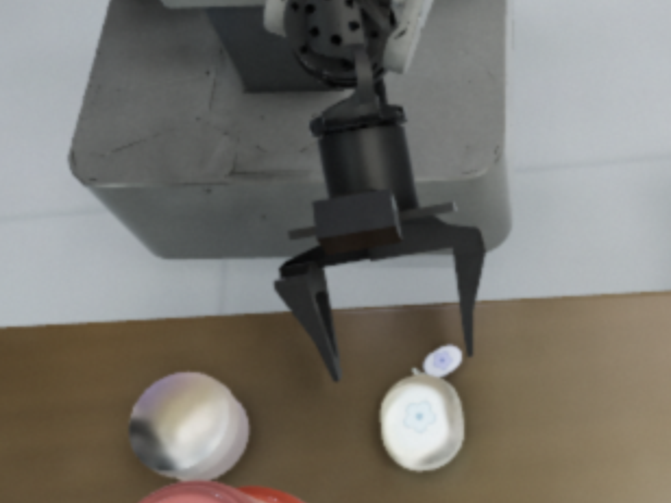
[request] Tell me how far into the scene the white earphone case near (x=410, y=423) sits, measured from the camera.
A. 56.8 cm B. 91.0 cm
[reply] A. 56.8 cm
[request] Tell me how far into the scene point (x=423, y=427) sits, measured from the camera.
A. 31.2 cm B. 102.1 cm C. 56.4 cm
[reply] C. 56.4 cm
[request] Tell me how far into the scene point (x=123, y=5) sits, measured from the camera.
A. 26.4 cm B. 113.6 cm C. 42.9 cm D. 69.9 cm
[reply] B. 113.6 cm
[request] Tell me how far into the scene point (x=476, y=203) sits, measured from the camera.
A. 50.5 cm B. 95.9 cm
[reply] B. 95.9 cm
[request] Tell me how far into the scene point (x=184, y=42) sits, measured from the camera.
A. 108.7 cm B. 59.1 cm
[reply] A. 108.7 cm
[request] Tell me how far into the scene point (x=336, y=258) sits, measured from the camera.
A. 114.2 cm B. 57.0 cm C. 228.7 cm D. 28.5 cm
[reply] B. 57.0 cm
